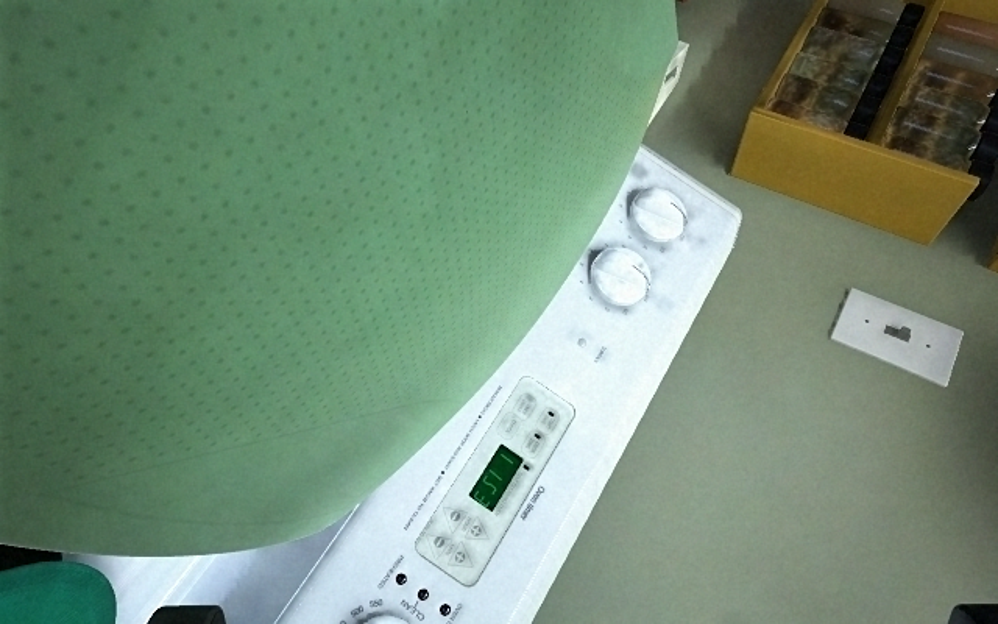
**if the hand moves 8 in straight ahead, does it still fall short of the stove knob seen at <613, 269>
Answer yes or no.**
Yes

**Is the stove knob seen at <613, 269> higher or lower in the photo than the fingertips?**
Higher

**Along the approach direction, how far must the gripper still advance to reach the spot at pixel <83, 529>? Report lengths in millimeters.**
19 mm

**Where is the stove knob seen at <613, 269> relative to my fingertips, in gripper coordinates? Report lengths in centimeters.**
8.3 cm to the right, 9.7 cm down and 42.8 cm forward

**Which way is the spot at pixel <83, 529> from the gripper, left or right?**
Left

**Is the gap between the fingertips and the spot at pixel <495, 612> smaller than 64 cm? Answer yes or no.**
Yes

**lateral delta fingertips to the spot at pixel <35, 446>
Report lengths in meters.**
0.075 m to the left

